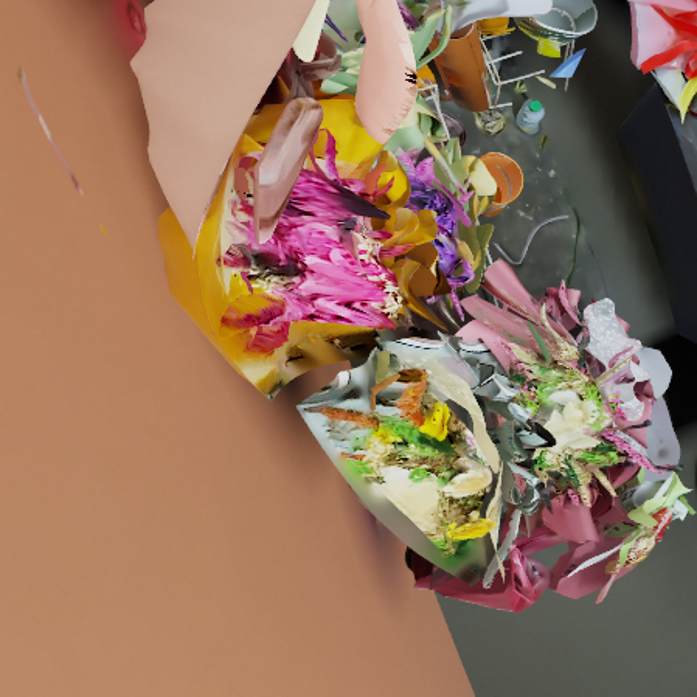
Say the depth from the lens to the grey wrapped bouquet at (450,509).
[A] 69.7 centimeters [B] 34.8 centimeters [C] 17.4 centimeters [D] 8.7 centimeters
A
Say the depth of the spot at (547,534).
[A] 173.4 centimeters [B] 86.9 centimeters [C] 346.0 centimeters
B
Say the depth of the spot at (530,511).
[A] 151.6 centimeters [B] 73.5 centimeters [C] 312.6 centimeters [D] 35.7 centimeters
B
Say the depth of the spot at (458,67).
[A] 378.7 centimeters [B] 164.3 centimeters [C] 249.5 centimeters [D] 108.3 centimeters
D
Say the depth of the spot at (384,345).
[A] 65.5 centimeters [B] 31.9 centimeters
A
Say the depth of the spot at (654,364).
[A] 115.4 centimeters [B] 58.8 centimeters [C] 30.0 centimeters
A
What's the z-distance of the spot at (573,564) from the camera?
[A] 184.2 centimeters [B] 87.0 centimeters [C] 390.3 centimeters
B
